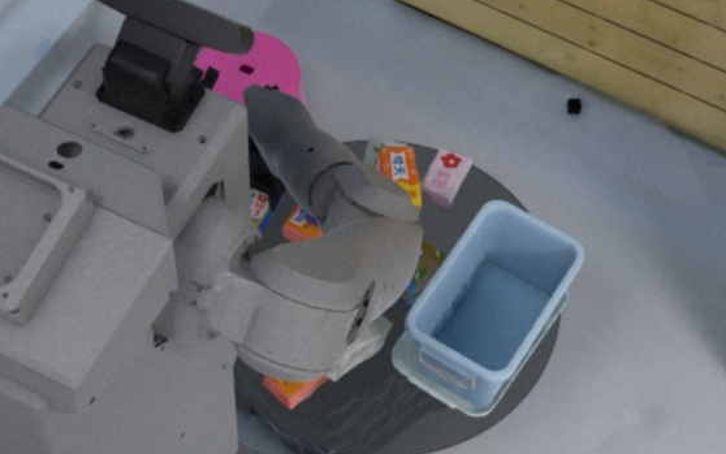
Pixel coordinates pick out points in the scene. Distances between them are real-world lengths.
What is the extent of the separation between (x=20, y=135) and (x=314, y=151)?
69.6cm

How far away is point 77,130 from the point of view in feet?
4.632

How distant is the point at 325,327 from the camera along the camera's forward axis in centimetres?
140.2

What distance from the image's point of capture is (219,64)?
283.6 cm

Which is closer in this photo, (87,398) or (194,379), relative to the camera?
(87,398)

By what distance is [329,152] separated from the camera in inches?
76.81

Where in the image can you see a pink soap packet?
(439, 187)

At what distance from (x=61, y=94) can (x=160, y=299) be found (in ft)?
0.903

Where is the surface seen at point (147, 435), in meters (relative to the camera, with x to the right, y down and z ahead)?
(-0.242, 0.234, 1.593)

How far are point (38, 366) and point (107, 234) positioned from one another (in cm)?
13.0

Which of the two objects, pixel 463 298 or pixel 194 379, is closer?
pixel 194 379

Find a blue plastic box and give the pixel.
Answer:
(513, 266)

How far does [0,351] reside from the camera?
1.218m

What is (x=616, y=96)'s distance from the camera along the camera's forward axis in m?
3.108

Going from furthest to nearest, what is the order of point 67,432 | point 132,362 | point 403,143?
point 403,143, point 132,362, point 67,432

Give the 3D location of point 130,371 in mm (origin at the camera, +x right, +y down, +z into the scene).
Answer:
(-237, 147, 1443)

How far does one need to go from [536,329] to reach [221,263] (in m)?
0.833

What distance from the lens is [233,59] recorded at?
2845 millimetres

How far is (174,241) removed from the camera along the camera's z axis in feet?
4.612
